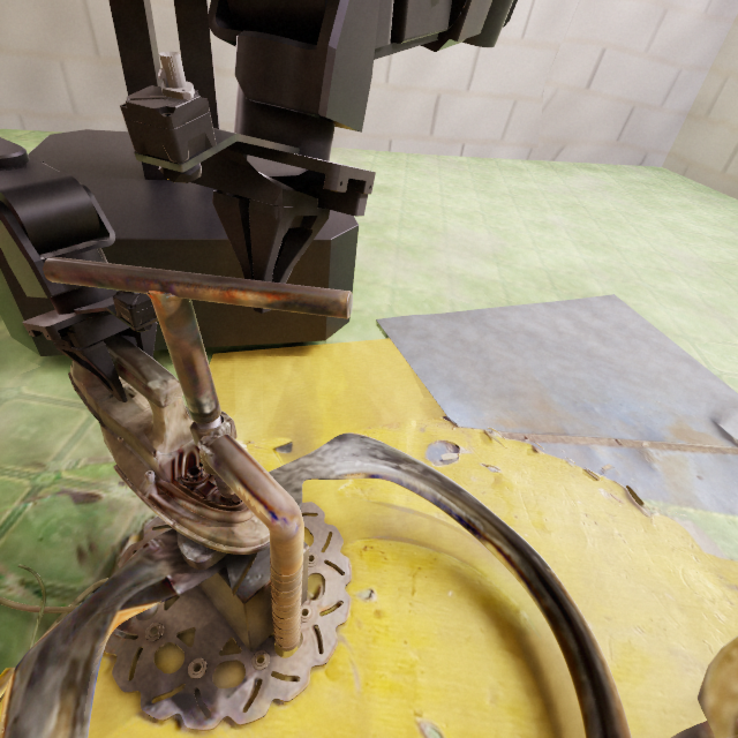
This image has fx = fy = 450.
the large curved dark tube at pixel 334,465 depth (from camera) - 52.8 cm
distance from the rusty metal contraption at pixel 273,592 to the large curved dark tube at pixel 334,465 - 15.7 cm
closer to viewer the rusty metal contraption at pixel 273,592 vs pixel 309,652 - the rusty metal contraption at pixel 273,592
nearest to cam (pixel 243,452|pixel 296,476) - pixel 243,452
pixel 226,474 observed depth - 34.1 cm
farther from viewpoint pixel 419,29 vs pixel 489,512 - pixel 489,512
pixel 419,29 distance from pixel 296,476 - 42.7 cm
